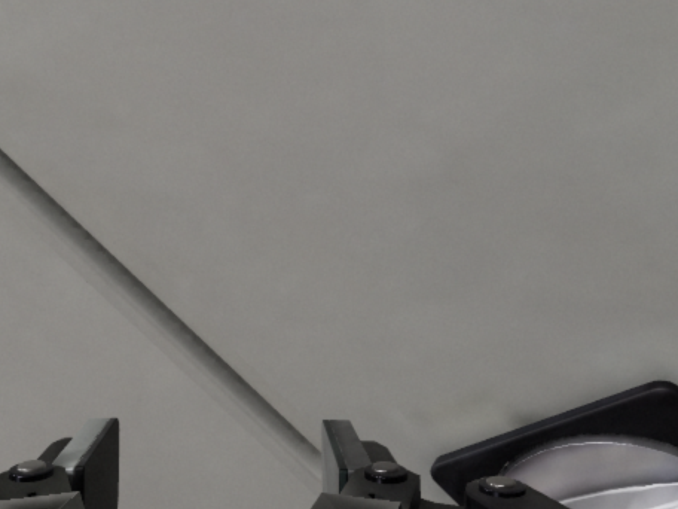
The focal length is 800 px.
<question>In this image, is pixel <653, 383> less than 80 millimeters from the tips of the fingers?</question>
<answer>No.</answer>
<question>Is pixel <366, 107> leftwards compared to the claw?</question>
<answer>No.</answer>
<question>Given the gripper's current pointing direction, how far ahead of the fingertips is pixel <366, 107>? Use mm. Use a full sentence.</question>
<answer>For the fingertips to be even with pixel <366, 107>, the arm must advance 20 millimeters.</answer>
<question>In the gripper's frame of reference, is pixel <366, 107> up or down from the jaws' axis, and how much? Use mm. Use a full sentence.</question>
<answer>The gripper's vertical error to pixel <366, 107>, expressed in its own frame, is 84 millimeters up.</answer>
